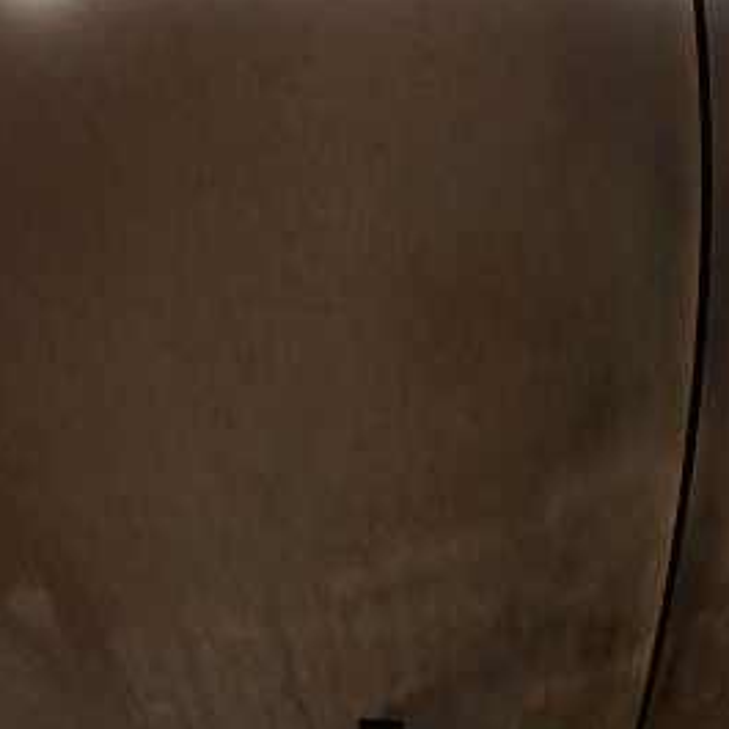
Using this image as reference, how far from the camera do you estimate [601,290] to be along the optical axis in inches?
3.52

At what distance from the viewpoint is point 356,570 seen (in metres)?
0.10

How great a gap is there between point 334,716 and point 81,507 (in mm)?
64

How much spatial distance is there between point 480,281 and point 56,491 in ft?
0.27

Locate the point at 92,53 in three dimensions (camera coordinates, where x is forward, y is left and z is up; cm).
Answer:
(8.7, 4.4, 5.3)

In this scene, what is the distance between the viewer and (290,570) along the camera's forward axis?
101 millimetres

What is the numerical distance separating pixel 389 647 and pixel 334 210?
76 mm

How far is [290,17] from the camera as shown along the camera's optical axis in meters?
0.09

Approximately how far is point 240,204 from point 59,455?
0.174ft

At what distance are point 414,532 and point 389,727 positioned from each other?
0.04 meters

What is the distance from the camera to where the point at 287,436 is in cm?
9.7

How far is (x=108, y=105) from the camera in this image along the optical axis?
88 millimetres

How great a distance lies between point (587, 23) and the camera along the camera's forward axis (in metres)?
0.08

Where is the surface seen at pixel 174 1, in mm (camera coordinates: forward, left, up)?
(85, 31, 59)

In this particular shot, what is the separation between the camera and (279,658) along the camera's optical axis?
0.10 meters

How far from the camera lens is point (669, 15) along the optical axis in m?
0.08

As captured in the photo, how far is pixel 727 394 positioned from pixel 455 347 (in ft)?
0.15

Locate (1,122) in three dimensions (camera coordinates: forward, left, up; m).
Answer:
(0.089, 0.062, 0.045)
